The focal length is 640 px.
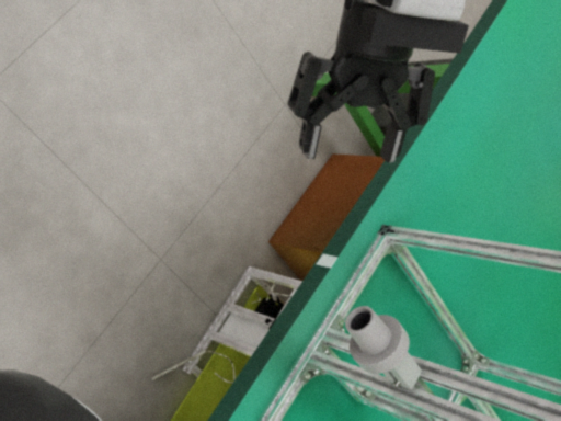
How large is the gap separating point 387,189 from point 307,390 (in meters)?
0.33

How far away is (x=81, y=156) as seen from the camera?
1.53m

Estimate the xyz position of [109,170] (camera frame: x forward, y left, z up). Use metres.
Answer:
(1.575, 0.421, 0.098)

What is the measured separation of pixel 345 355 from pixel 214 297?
0.89 meters

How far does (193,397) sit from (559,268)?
48.57 inches

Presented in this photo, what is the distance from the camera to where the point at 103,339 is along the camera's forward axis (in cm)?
161.4

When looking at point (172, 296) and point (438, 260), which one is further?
point (172, 296)

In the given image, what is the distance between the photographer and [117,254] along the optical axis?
1.61 metres

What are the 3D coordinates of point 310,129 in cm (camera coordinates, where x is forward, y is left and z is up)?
(64.1, -3.0, 8.1)

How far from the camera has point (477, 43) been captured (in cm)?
113.7

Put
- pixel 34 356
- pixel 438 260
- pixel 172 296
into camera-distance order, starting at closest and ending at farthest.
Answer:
pixel 438 260
pixel 34 356
pixel 172 296

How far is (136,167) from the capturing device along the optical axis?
5.325 ft

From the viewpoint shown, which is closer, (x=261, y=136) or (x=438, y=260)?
(x=438, y=260)

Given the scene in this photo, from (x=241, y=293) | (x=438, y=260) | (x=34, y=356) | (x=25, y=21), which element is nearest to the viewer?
(x=438, y=260)

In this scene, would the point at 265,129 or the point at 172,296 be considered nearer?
the point at 172,296

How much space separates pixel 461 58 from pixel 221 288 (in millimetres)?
994

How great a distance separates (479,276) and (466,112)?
1.023 feet

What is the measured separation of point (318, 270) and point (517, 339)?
605 mm

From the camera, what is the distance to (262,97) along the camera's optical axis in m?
1.86

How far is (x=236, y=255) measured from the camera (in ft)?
6.11

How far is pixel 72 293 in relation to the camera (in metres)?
1.55

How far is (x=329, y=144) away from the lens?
206.3cm

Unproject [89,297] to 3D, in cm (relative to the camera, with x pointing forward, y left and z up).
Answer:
(157.7, 47.0, -21.4)
